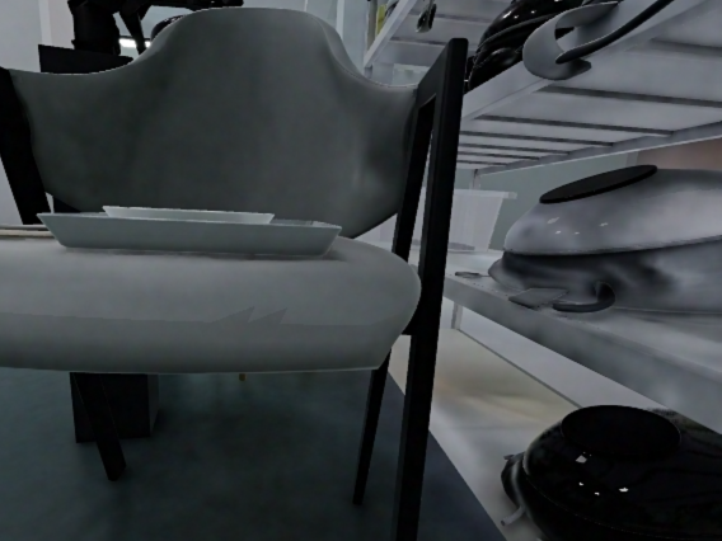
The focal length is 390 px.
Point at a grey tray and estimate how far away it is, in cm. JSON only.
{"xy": [322, 240], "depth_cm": 28.4}
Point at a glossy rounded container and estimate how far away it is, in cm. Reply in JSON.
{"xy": [604, 255], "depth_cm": 62.3}
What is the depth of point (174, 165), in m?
0.625
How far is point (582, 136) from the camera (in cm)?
109.8
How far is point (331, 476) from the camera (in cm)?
73.8
